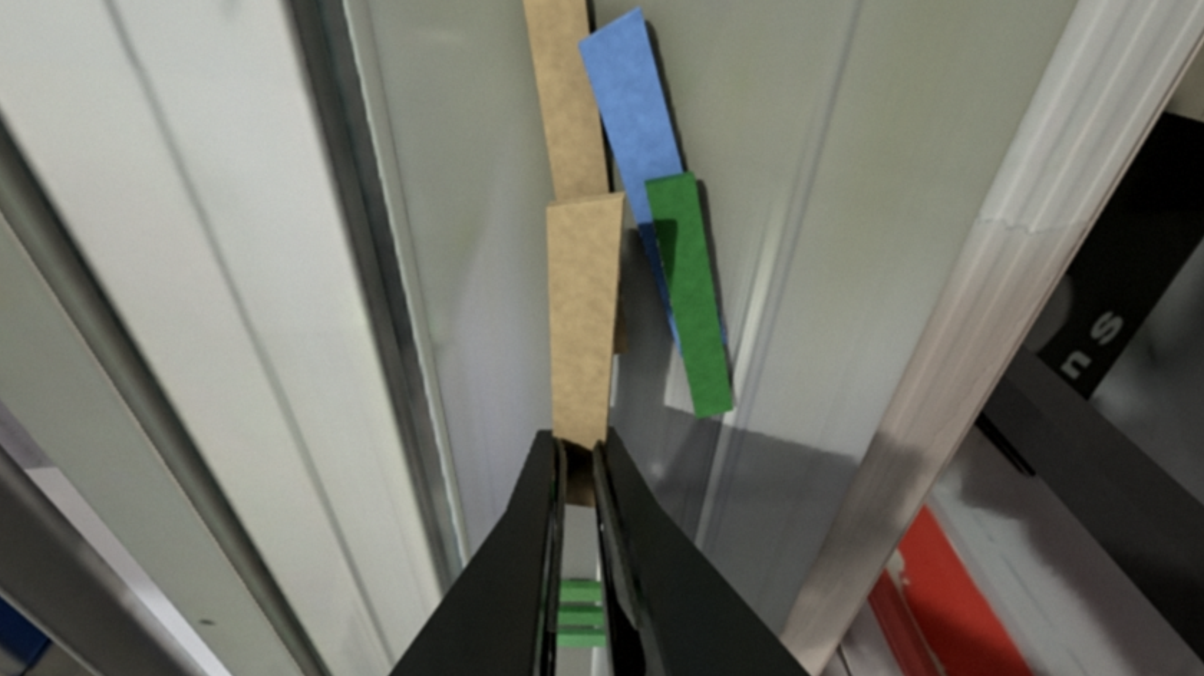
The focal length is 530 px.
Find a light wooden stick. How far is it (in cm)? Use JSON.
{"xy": [579, 378], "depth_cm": 11.2}
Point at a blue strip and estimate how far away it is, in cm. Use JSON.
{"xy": [603, 52], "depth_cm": 10.0}
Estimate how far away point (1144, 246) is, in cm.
68.3
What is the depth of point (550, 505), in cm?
9.8
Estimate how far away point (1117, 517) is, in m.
0.342
